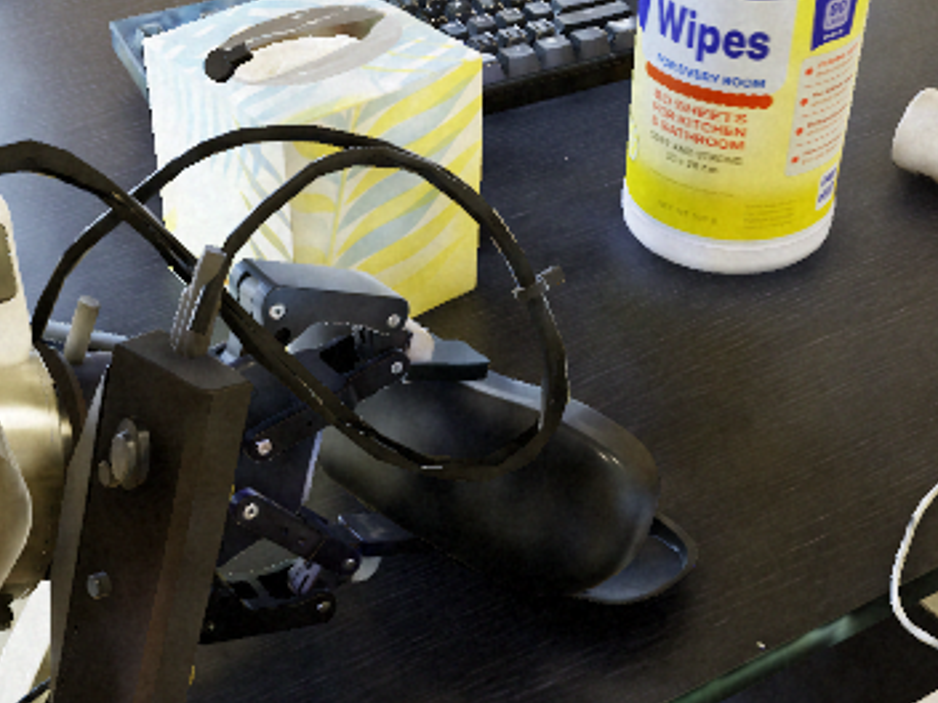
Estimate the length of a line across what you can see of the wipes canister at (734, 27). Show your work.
Real size ≈ 10.6 cm
Edges: (636, 17), (863, 42)
Apparent size = √((863 − 636)² + (42 − 17)²) = 228 px
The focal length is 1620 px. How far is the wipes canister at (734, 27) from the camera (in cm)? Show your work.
Distance = focal length × real size / apparent size = 1620 × 10.6 / 228 = 75.3 cm
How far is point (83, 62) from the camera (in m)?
1.010
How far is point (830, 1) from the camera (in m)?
0.727
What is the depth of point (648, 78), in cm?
78.1
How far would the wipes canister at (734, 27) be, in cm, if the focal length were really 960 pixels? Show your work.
Distance = focal length × real size / apparent size = 960 × 10.6 / 228 = 44.6 cm
